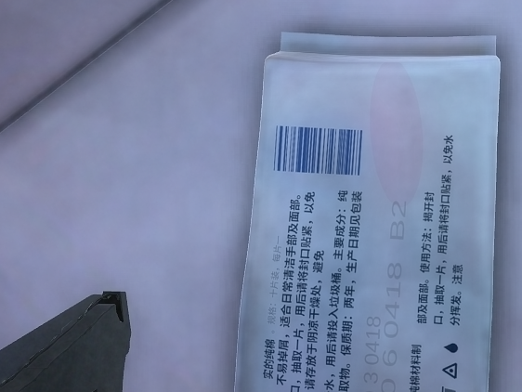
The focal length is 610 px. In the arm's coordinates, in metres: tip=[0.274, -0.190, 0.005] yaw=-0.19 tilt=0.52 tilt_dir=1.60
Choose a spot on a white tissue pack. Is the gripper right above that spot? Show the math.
White tissue pack: pixel (385, 229)
Spot straight below the gripper: (358, 316)
Offset right in the image ≈ 0.004 m
Offset up in the image ≈ 0.015 m
Image right, in the arm's axes = (cos(yaw), sin(yaw)) = (cos(-0.19), sin(-0.19)) = (0.982, -0.189)
Image up, in the arm's axes = (-sin(yaw), cos(yaw)) = (0.189, 0.982)
Move = offset right × image right + offset up × image up = 0.004 × (0.982, -0.189) + 0.015 × (0.189, 0.982) = (0.007, 0.014) m
Target = tip + move = (0.274, -0.190) + (0.007, 0.014) = (0.281, -0.176) m
Distance to move = √(0.007² + 0.014²) = 0.016 m
Lined up (within 0.02 m)? 0.016 < 0.02, so yes
